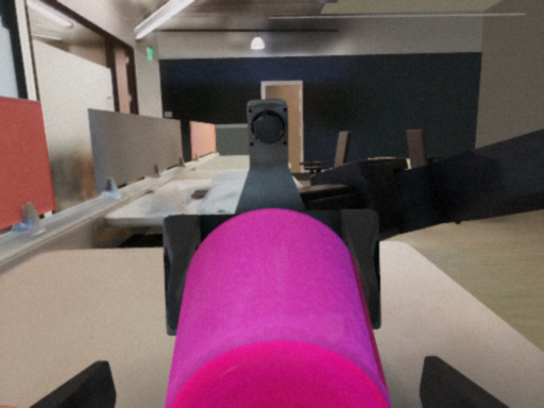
Input: Does the camera see the surface at column 60, row 329 at a greater distance than the surface at column 401, row 367? Answer yes or no.
Output: Yes
Input: I'm wondering how far the surface at column 190, row 216 is from the surface at column 401, row 367. [meters]
Output: 0.371 m
Input: What is the direct line distance between the surface at column 507, row 370 and the surface at column 182, row 206 in meters?
Output: 1.143 m
Input: Is the surface at column 190, row 216 farther from the camera than the surface at column 507, row 370, or is it the other way around?
Output: The surface at column 507, row 370
Input: What distance is the surface at column 182, row 206 from the camera at in meters?
Output: 1.401 m
Input: I need the actual distance from the surface at column 394, row 398 to the surface at column 60, row 329, not the on-screen one. [meters]
Output: 0.475 m
Input: What depth does the camera see the surface at column 345, row 198 at in meters?
Output: 0.430 m
Input: Camera distance of the surface at column 394, row 398 in meters?
Output: 0.406 m
